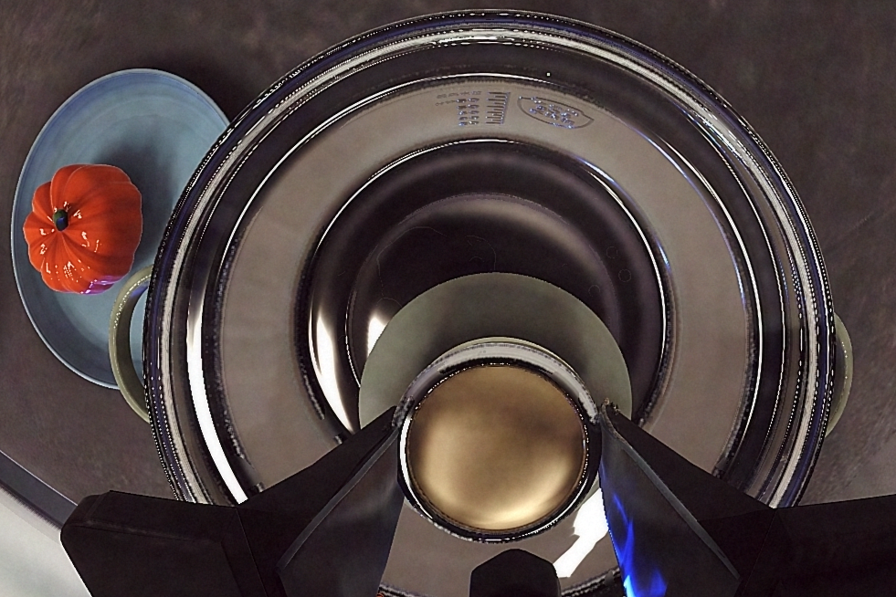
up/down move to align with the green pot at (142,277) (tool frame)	0.022 meters up
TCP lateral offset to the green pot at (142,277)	0.136 meters to the left
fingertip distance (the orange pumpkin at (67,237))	0.272 meters
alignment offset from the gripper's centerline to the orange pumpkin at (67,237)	0.238 meters to the left, 0.029 meters up
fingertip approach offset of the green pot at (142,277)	0.064 meters
